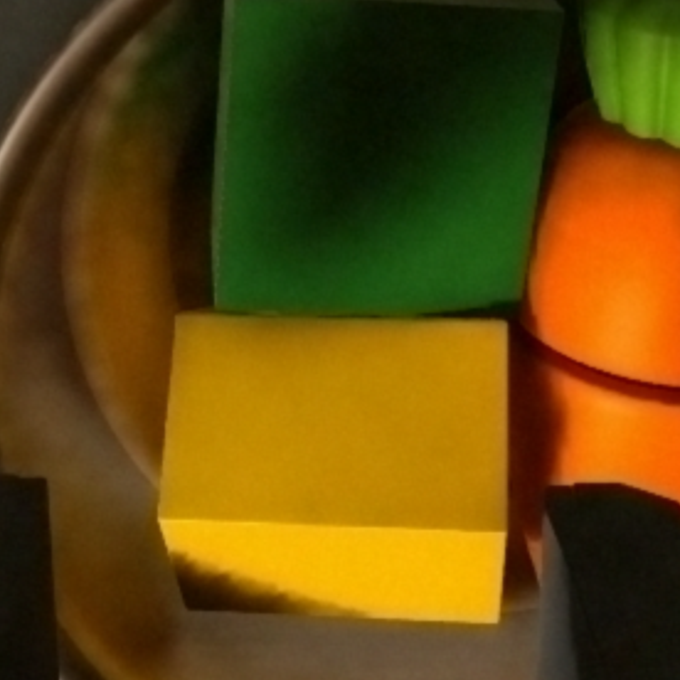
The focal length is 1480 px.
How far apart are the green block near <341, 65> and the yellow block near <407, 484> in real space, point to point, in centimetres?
4.8cm
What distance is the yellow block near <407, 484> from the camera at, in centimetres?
17.0cm
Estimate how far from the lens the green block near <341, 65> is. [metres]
0.161m
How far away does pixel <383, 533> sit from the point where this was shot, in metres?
0.170m
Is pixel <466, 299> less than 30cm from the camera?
Yes
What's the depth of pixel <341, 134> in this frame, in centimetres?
16.5cm
